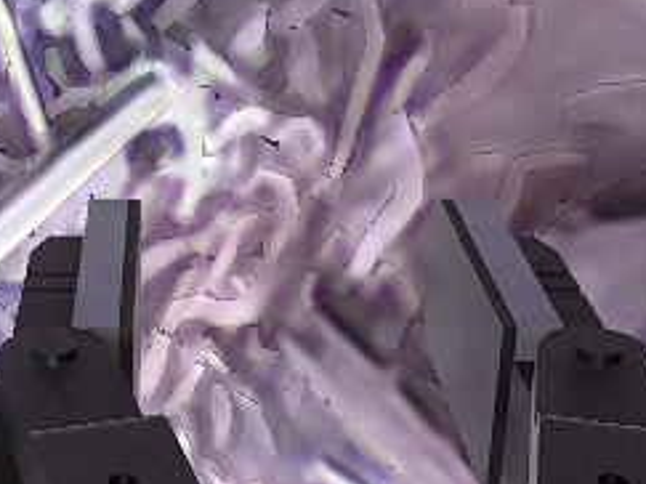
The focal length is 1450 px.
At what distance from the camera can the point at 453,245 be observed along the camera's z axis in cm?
18.2

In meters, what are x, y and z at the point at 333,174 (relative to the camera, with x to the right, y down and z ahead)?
(0.002, -0.014, 0.302)

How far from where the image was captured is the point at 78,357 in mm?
146

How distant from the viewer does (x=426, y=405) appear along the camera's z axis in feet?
0.972

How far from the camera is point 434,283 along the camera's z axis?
0.193 m

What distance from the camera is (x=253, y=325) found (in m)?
0.325

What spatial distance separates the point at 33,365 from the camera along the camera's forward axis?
5.68 inches

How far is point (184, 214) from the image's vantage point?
322 millimetres

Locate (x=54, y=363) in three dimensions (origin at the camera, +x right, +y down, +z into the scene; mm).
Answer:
(-27, 12, 144)

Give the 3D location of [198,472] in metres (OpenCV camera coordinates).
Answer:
(-0.030, 0.055, 0.352)

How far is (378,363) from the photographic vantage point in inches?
11.88

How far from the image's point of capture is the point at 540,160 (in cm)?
26.8
